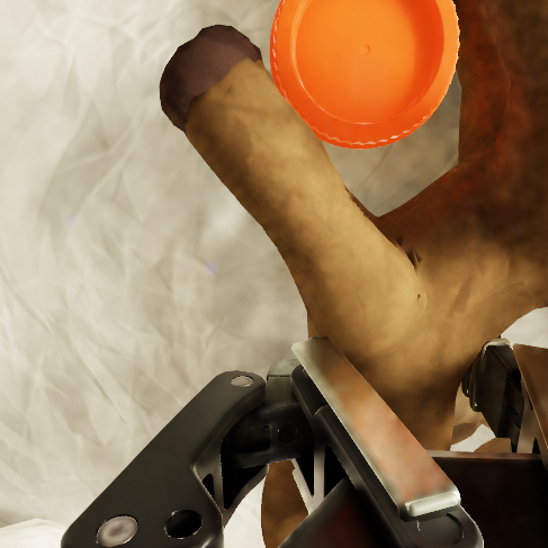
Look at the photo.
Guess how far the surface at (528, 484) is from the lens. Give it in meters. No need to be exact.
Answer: 0.08 m
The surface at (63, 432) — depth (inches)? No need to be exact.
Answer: 9 in
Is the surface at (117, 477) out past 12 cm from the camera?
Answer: No
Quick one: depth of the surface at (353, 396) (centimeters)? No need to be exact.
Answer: 9 cm
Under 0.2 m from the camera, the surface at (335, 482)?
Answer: Yes
